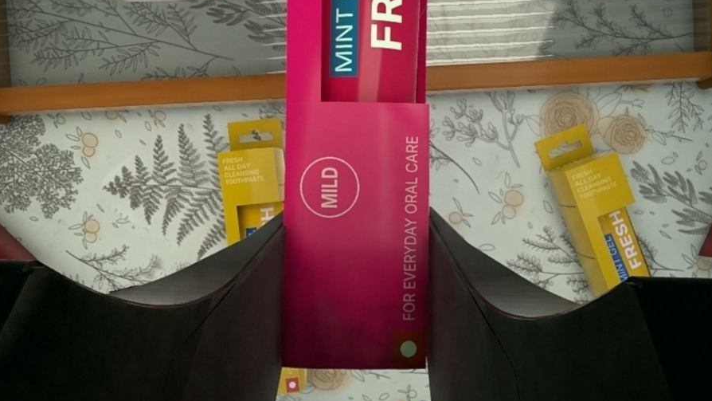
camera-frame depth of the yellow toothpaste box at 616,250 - 31.5 centimetres.
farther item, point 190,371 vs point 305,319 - Point 305,319.
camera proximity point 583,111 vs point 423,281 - Point 423,281.
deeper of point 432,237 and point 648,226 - Point 648,226.
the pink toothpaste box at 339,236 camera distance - 12.3 centimetres.
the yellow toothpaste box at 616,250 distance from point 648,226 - 4.5 centimetres.
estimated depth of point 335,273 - 12.3 centimetres.
